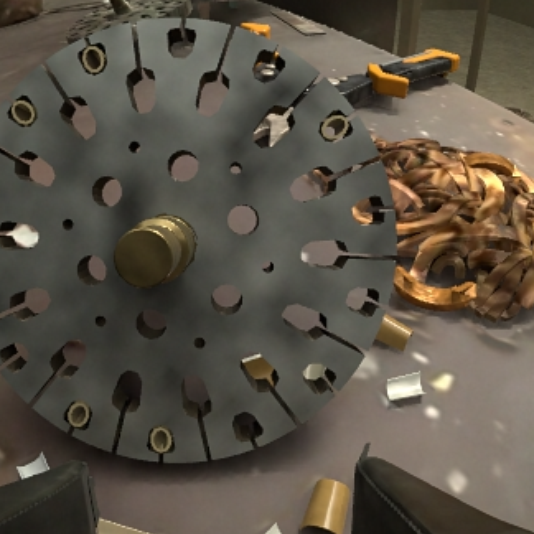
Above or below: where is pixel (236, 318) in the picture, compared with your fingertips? above
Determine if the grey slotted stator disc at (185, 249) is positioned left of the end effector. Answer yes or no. yes
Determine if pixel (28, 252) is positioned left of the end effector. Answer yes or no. yes
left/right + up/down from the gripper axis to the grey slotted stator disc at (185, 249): left 1.1 centimetres, up 3.2 centimetres
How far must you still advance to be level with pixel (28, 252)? 6.1 centimetres
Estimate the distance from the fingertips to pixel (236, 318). 6.4 centimetres
